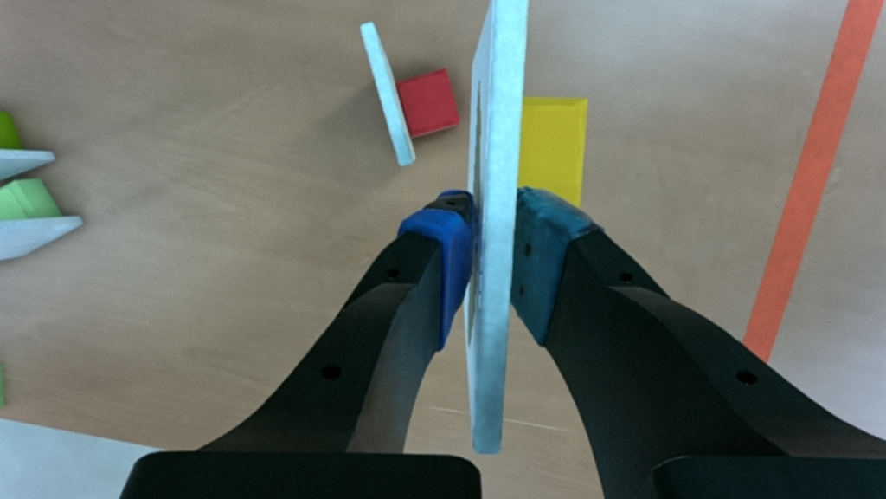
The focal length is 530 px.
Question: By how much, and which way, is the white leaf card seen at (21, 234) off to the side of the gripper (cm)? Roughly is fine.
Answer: left by 25 centimeters

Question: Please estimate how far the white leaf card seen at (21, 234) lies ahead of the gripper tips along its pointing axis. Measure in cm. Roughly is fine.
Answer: roughly 14 centimeters

